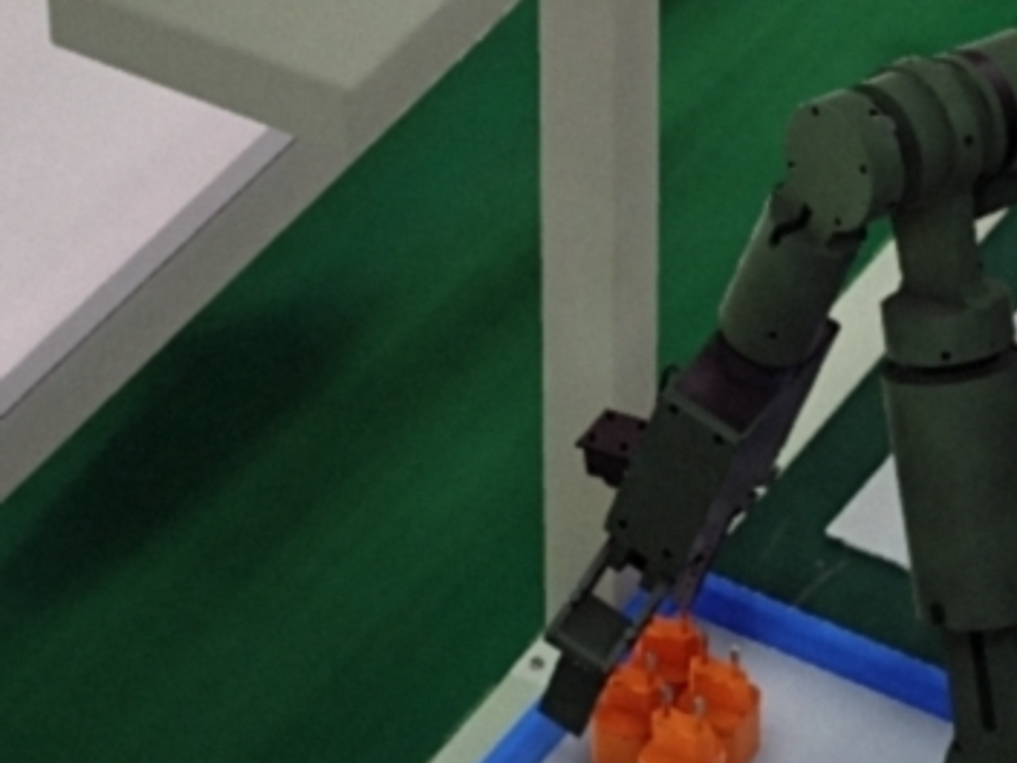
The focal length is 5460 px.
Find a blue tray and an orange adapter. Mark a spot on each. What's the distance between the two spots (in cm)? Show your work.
Blue tray: pixel (732, 611), depth ≈ 267.8 cm
Orange adapter: pixel (686, 761), depth ≈ 255.4 cm
Difference across the image ≈ 5.7 cm
Depth difference = 267.8 - 255.4 = 12.4 cm
Distance = √(difference across the image² + depth difference²) = √(5.7² + 12.4²) = 13.6 cm
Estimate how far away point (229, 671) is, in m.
2.67
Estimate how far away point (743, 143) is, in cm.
302.4
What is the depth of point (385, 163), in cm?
300.0
